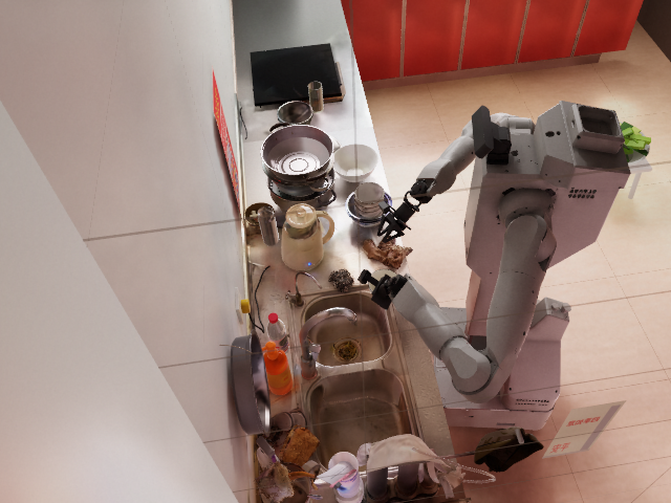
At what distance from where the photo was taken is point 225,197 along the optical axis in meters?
2.041

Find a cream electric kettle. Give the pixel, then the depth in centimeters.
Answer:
[306,233], 219.0 centimeters

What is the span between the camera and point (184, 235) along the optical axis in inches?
49.24

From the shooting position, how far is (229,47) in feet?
9.890

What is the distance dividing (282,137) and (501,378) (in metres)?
1.332

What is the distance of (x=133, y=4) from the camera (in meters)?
1.090

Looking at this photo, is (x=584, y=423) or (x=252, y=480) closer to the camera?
(x=584, y=423)

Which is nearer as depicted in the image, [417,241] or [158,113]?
[158,113]

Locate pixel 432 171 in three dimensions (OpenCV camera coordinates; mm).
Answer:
(346, -286, 2175)

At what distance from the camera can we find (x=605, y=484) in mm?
2542

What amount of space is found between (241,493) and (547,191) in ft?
3.786

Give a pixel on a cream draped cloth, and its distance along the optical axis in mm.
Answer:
[390, 451], 1540 mm

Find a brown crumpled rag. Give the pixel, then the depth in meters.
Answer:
[396, 255], 2.298 meters

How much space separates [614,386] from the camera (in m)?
2.810

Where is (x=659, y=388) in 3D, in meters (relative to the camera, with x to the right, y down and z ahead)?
(1.500, 0.632, 2.792)

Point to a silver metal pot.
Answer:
(305, 152)

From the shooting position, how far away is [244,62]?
3180 millimetres

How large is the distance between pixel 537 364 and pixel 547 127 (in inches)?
43.89

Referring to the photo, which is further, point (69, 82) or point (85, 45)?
point (85, 45)

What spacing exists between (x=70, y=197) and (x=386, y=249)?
1.720 m

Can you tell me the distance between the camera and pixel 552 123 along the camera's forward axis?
66.95 inches
